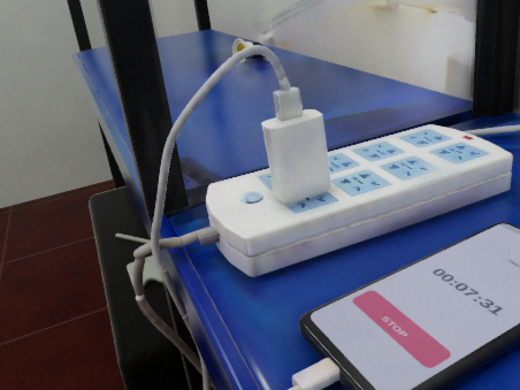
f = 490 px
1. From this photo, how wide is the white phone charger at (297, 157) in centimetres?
4.2 cm.
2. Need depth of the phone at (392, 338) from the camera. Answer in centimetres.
24.2 cm.
